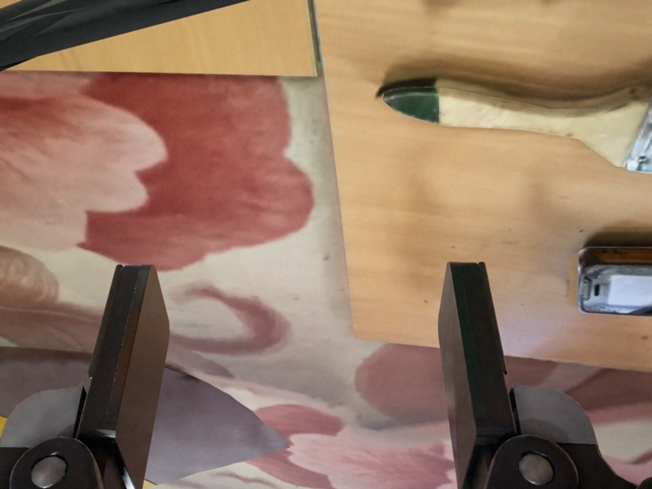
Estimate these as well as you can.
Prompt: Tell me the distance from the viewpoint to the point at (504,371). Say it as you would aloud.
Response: Twelve centimetres.

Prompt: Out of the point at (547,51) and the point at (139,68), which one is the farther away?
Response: The point at (139,68).

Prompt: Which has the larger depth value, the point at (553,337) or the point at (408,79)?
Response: The point at (553,337).

